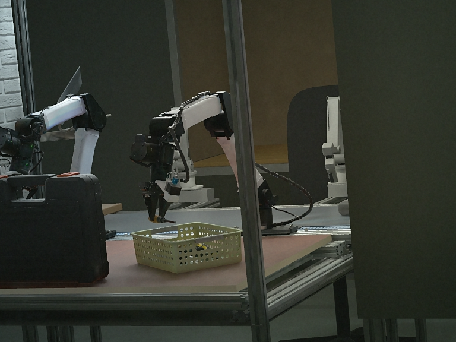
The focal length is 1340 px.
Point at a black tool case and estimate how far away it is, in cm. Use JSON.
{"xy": [57, 241], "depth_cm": 340.5}
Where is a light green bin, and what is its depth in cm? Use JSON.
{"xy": [227, 255], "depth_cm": 358.2}
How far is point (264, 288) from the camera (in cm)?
314.4
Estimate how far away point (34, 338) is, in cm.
465.6
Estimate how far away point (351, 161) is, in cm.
298.9
